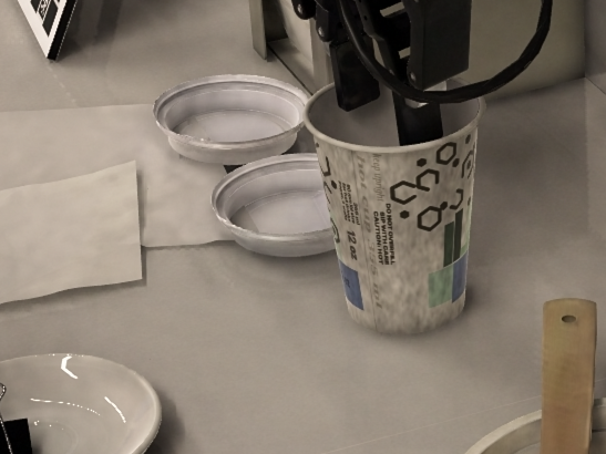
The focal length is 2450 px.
Input: Could you work out the distance between the white paper located at (89, 243) and the shallow white container located at (229, 119)?
Output: approximately 0.16 m
Input: Say the depth of the wooden spatula located at (558, 361).
Output: approximately 1.09 m
Input: Tell me the distance between the wooden spatula located at (558, 361) and the surface at (563, 262).
Output: approximately 0.21 m
Input: Find the depth of the shallow white container located at (229, 119).
Output: approximately 1.46 m
Input: If I'm looking through this camera, how far away is the white paper located at (89, 243)?
Output: approximately 1.33 m
